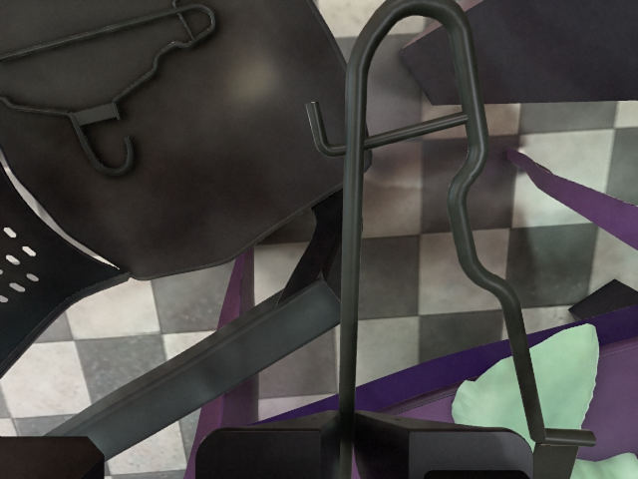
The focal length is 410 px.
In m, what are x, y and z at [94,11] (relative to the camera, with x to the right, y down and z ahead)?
(-0.260, -0.264, 0.475)

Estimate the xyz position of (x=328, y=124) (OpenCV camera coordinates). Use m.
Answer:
(0.012, -0.143, 0.511)

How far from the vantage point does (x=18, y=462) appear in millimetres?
80

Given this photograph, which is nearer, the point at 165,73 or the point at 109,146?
the point at 165,73

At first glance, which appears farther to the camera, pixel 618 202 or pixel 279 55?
pixel 618 202

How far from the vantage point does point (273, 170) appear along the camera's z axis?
0.528 metres

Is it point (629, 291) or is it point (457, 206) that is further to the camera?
point (629, 291)

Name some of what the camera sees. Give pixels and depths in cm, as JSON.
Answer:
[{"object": "dark grey hanger", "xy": [109, 110], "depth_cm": 51.0}]

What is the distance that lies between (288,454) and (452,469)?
1.49 inches

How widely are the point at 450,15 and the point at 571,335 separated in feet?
0.817

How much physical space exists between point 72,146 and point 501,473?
60.2cm

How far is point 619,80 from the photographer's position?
1.187 ft

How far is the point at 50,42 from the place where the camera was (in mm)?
479

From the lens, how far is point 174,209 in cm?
55.8

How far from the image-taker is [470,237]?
0.129 metres

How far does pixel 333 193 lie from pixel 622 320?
32.5 cm

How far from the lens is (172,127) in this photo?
526 millimetres

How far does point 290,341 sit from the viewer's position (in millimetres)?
383
